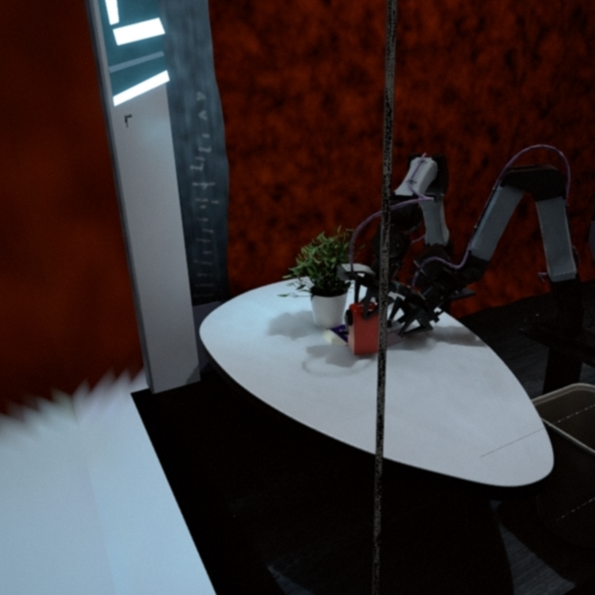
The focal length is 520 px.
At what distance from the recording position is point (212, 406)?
5.183ft

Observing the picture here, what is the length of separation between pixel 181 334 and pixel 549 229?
3.558 feet

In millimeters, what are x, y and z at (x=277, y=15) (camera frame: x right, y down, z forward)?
(-57, -810, 1482)

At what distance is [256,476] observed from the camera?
1.285m

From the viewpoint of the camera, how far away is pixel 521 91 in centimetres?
201.0

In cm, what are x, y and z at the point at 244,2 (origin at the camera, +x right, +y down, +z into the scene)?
(-14.6, -82.1, 143.7)

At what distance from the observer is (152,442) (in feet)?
4.682

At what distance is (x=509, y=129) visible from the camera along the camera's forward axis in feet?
6.671

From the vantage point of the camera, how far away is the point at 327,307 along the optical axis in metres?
1.351

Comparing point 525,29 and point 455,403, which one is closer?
point 455,403

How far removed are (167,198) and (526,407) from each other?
107.1 centimetres

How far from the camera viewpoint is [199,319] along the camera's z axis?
1699mm

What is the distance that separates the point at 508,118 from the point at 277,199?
1028 mm

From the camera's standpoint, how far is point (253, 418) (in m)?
1.513

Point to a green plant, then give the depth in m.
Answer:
(327, 291), 1.362 m

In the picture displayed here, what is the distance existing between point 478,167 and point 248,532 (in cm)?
159.8

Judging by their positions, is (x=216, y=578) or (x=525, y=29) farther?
(x=525, y=29)

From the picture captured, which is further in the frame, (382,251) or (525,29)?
(525,29)
